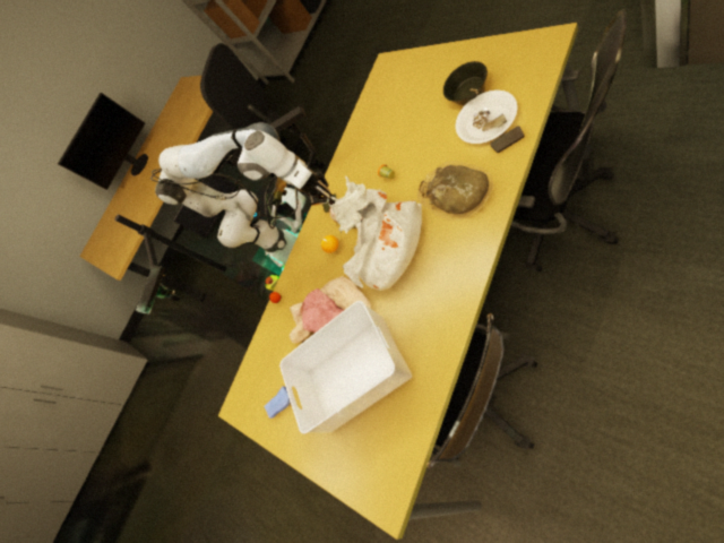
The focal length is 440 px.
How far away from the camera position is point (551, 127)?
6.185ft

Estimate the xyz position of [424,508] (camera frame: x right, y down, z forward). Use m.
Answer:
(0.214, 0.808, 1.503)

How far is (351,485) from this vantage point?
1.390 metres

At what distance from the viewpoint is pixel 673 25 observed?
79.75 inches

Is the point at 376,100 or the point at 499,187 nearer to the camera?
the point at 499,187

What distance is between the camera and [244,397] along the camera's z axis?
177.8 cm

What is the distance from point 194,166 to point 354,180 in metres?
0.708

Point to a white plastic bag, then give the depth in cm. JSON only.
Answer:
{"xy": [376, 256], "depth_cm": 153.5}

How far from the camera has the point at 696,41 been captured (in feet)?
6.764

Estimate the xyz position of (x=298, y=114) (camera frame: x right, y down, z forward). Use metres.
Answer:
(-0.261, -0.641, 1.803)

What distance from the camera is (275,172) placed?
134.2 cm

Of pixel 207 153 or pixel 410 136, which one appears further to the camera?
pixel 410 136

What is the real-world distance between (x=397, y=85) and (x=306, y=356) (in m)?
1.274

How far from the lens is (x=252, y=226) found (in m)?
1.899

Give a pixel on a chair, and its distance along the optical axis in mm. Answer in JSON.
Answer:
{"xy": [557, 154], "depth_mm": 1823}

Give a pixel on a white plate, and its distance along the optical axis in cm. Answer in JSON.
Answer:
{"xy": [481, 111], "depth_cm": 166.5}

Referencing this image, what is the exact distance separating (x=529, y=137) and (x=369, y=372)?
3.212 ft

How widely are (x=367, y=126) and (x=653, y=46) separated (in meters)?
1.492

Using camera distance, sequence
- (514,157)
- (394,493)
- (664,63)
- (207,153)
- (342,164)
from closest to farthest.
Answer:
(394,493), (207,153), (514,157), (342,164), (664,63)

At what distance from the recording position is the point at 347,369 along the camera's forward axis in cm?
156.0

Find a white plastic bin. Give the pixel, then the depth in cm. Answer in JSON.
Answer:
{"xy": [354, 370], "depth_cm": 154.3}
